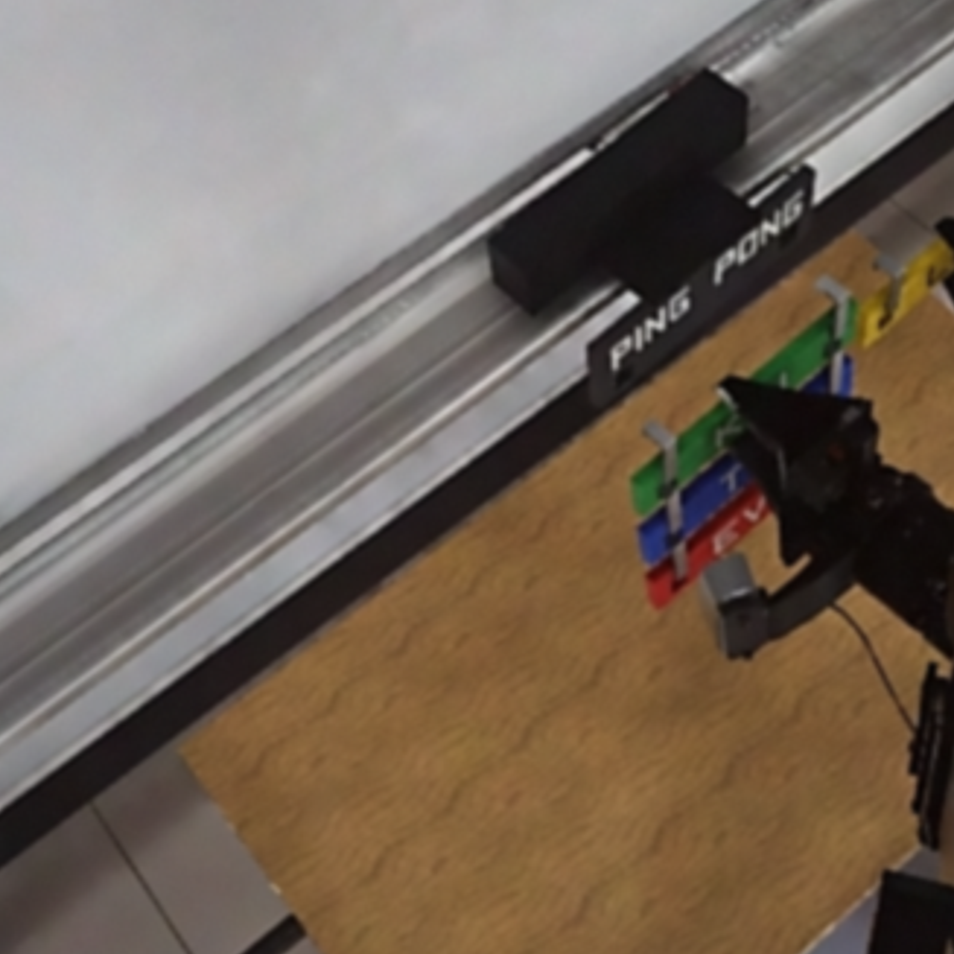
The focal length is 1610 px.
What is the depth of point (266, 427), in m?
0.819
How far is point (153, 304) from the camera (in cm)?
71.3
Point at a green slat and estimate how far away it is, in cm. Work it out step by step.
Pixel: (716, 424)
Edge pixels: (630, 483), (724, 403)
Size in the image = √((724 − 630)² + (483 − 403)²) = 123 px
True size ≈ 6.7 cm
Distance = focal length × true size / size in the image = 1610 × 6.7 / 123 = 87.7 cm
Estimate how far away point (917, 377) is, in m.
1.176
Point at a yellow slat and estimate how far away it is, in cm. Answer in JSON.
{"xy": [908, 284], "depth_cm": 93.4}
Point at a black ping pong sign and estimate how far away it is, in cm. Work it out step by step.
Pixel: (628, 220)
Edge pixels: (595, 155), (720, 306)
Size in the image = √((720 − 595)² + (306 − 155)²) = 196 px
True size ≈ 10.7 cm
Distance = focal length × true size / size in the image = 1610 × 10.7 / 196 = 87.9 cm
